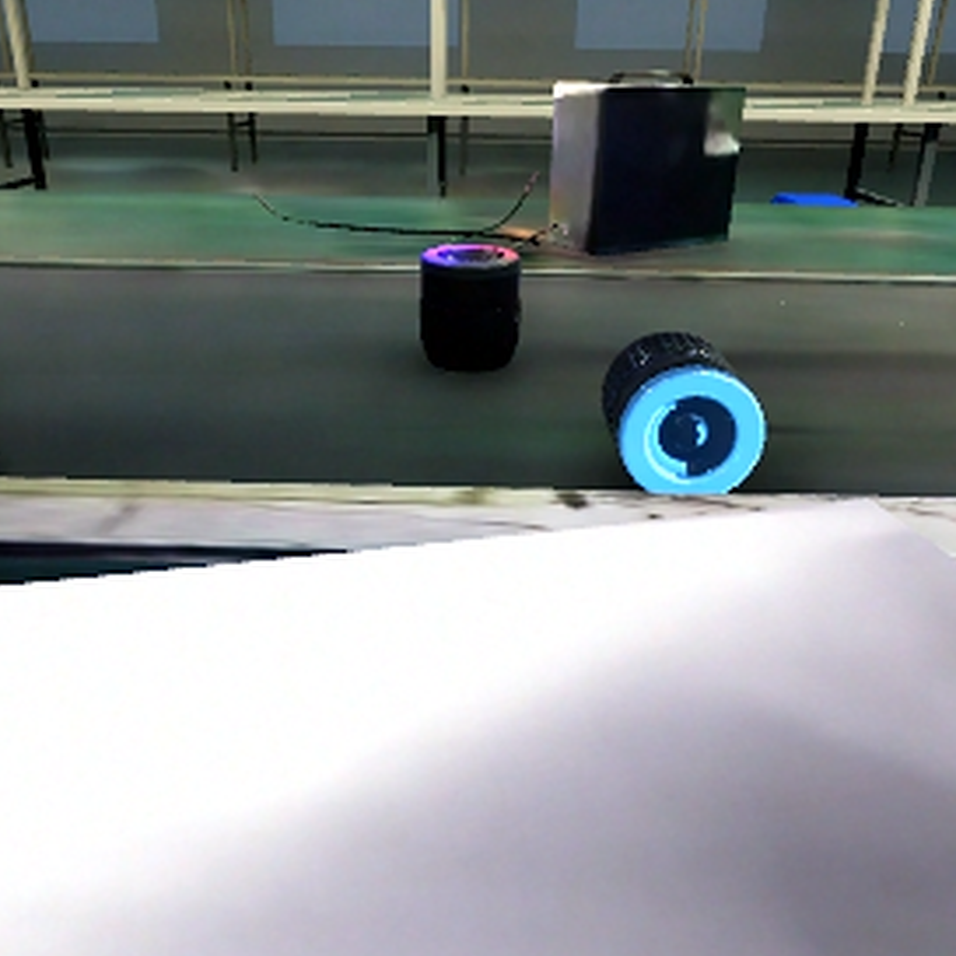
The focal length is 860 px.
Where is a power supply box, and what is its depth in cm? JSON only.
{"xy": [604, 155], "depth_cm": 74.1}
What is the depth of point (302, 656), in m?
0.193
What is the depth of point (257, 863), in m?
0.144
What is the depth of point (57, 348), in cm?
53.3
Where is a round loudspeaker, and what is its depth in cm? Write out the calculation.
Position in the image: (456, 281)
Opposite edges: (420, 308), (521, 308)
Span in pixels = 521 - 420 = 101 px
Actual span ≈ 5.8 cm
Distance from the camera = focal length × actual span / span in pixels = 860 × 5.8 / 101 = 49.4 cm
